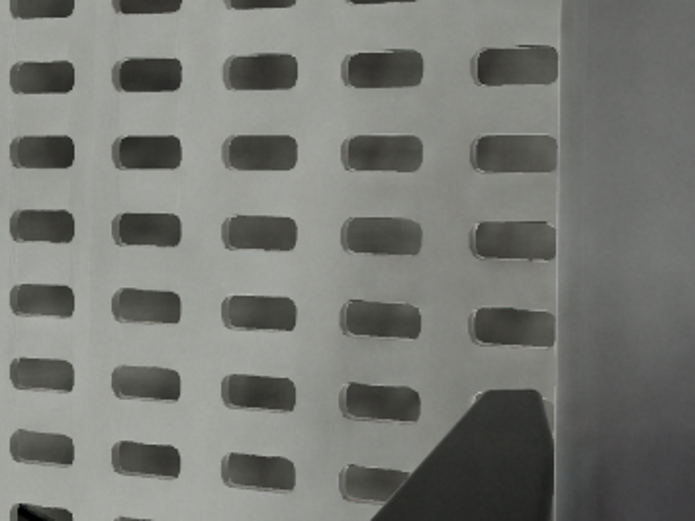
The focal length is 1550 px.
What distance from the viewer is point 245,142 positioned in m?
0.23

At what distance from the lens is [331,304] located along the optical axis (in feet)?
0.59

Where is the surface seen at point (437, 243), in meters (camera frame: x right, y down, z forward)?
(0.010, -0.002, 0.172)

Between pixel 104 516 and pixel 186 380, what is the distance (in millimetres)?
22

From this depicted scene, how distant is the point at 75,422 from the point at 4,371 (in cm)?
1.3

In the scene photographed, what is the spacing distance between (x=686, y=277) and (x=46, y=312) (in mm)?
196

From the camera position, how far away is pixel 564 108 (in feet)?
0.20

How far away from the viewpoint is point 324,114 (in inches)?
6.99

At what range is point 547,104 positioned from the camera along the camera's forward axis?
0.17 meters

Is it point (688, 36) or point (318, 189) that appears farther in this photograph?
point (318, 189)

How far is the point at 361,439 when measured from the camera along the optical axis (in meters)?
0.18

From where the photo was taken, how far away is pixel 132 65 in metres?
0.24

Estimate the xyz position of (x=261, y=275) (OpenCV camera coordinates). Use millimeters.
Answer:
(-10, 2, 183)

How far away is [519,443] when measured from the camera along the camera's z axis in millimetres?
96

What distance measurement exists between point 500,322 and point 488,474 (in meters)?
0.13

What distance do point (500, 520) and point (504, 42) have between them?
92mm

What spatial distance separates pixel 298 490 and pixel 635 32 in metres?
0.13

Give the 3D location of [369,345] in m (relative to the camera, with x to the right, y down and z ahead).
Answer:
(0.002, 0.010, 0.177)

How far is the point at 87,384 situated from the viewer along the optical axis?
19.5 cm
